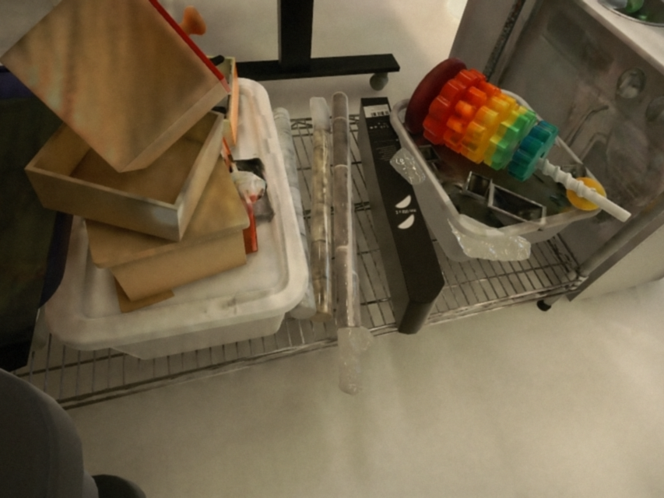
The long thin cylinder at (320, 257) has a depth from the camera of 68.8 cm.
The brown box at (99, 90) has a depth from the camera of 33.8 cm.
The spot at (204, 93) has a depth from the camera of 35.1 cm.
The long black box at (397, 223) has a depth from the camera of 64.3 cm.
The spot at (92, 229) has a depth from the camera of 41.7 cm.
